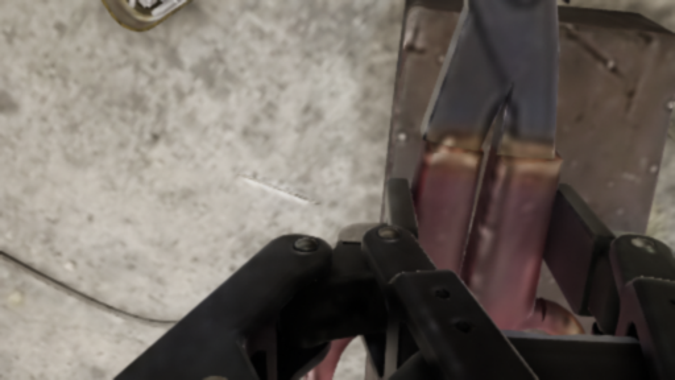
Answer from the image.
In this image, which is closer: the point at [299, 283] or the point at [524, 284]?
The point at [299, 283]
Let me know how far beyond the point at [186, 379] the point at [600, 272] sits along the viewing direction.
Around 47 mm
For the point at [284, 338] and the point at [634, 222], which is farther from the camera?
The point at [634, 222]
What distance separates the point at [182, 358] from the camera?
Around 83 mm
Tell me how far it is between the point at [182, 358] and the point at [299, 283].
Around 30 mm
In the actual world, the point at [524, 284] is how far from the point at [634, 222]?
Around 115 mm
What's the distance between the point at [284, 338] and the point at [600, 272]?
Around 72 mm
